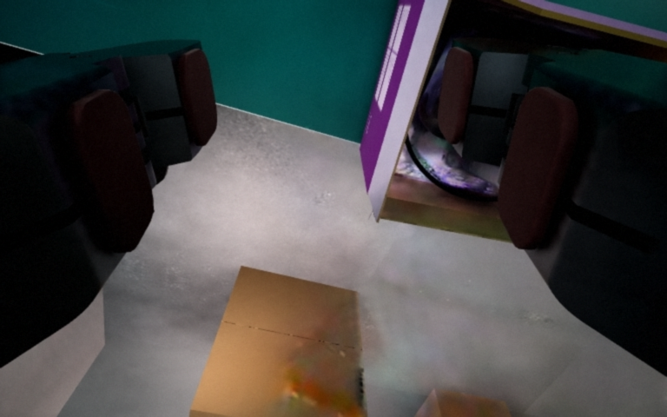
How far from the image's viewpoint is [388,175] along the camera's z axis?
0.253 metres

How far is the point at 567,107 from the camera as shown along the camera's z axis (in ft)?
0.190

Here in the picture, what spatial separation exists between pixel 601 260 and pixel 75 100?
0.089 metres

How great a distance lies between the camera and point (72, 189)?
2.27 inches

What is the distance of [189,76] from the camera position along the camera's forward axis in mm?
111

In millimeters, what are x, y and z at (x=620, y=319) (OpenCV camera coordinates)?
(44, 17, 55)

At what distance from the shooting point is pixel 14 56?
0.769 m

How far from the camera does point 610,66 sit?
7.0 centimetres

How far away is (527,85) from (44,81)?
0.336ft

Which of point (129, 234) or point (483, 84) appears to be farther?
point (483, 84)

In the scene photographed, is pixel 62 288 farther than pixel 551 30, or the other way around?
pixel 551 30

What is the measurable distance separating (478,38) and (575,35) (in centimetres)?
22.8

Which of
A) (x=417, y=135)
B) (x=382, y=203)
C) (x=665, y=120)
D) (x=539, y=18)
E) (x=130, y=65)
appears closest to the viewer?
(x=665, y=120)

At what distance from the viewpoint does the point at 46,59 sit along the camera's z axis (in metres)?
0.083

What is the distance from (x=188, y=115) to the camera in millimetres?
114

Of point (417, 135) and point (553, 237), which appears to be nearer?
point (553, 237)

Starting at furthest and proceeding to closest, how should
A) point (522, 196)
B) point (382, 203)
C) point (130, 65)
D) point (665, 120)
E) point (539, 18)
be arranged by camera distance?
point (539, 18) > point (382, 203) > point (130, 65) > point (522, 196) > point (665, 120)

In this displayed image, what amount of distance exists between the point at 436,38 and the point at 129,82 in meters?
0.166

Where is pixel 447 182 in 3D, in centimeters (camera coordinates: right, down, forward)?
(11.4, -2.5, 35.5)

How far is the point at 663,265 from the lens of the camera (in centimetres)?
4.8

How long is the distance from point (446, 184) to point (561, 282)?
0.304 meters

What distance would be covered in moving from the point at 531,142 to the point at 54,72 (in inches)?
3.61

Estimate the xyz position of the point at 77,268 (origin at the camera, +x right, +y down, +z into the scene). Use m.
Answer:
(-0.043, 0.010, 0.060)
